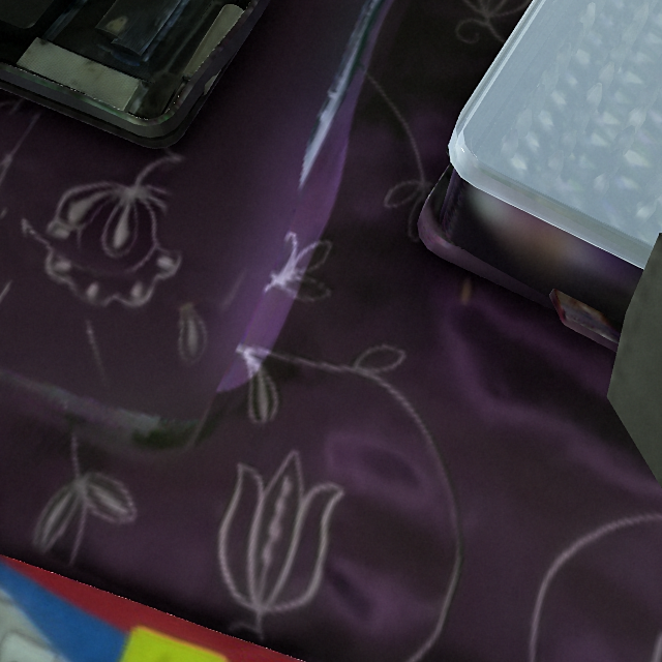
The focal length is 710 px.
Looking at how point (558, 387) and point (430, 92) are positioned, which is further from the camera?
point (430, 92)

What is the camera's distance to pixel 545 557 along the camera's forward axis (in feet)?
0.56

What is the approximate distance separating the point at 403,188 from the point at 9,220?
11.3 cm

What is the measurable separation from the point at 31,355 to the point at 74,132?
0.232ft

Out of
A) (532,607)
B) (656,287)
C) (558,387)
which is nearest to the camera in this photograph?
(656,287)

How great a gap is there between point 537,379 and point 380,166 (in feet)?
0.26

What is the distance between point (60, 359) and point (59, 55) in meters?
0.09

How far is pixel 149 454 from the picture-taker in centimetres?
17.9

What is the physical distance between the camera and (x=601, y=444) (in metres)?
0.18

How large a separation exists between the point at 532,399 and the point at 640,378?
0.327ft

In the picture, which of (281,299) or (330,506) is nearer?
(330,506)

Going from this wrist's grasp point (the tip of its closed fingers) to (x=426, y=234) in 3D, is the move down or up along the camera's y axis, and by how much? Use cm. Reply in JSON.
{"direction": "up", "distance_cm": 2.2}

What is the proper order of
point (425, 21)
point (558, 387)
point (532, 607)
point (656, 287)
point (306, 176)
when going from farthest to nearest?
1. point (425, 21)
2. point (306, 176)
3. point (558, 387)
4. point (532, 607)
5. point (656, 287)

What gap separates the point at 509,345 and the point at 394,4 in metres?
0.12

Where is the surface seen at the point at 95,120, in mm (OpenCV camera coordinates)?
(-69, -62, 209)

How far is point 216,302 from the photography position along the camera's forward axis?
195 millimetres

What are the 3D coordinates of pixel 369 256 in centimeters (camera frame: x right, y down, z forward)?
(1.1, -2.1, 20.1)

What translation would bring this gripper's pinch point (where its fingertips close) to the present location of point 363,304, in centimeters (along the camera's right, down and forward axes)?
(1.1, -0.2, 10.4)

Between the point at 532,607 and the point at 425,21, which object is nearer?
the point at 532,607

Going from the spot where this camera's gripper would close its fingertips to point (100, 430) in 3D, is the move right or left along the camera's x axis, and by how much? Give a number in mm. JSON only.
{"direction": "left", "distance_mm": 56}

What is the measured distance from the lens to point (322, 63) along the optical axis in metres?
0.23

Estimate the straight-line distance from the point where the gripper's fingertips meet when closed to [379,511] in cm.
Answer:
9.7

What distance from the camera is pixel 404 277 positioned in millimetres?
199

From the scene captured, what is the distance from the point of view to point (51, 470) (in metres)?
0.18

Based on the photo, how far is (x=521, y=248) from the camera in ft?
0.58

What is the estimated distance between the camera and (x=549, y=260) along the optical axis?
175mm

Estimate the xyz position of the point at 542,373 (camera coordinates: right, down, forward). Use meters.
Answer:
(0.056, 0.011, 0.189)
